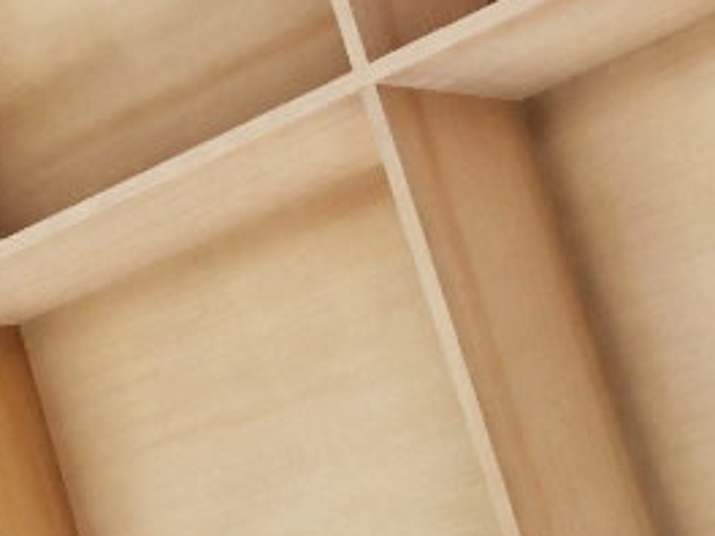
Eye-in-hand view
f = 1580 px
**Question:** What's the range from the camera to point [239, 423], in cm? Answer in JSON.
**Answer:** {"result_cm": 26.4}

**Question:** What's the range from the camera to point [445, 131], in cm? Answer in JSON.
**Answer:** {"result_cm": 21.0}

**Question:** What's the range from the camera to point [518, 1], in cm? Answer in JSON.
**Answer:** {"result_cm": 18.8}

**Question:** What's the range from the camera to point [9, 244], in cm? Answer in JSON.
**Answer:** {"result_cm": 23.6}

